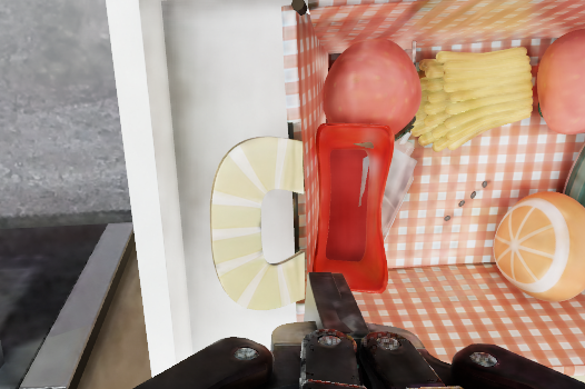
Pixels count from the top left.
Is point [236, 162] sitting left or right of the fingertips? Reply in plain English. -> Confirmed: left.
Relative to the TCP, is the orange plushie at [537, 239] off to the right? (yes/no) -> yes
Quick sanity check: is the yellow toy fries at [458, 80] closer than 0.41 m to the end effector tips? (yes/no) -> yes
Should the end effector go left or right so it's aligned with the red plush fruit at [576, 91]? Reply in plain English. -> I'm going with right.
Compute the distance along the gripper's forward axis from the finger tips to the red container at [362, 238]. Report lengths in m. Reply in plain English. -> That'd be 0.161 m.
How much lateral travel brings the tool tip in line with the red container at [362, 238] in m? Reply in plain English. -> Should be 0.048 m to the right.
how far to point [397, 127] from gripper tips in each direction
Report lengths in m. Reply in plain English. -> Travel 0.057 m to the right, 0.025 m up and 0.146 m forward.
Is point [190, 247] leftwards compared to the claw? (yes/no) -> yes
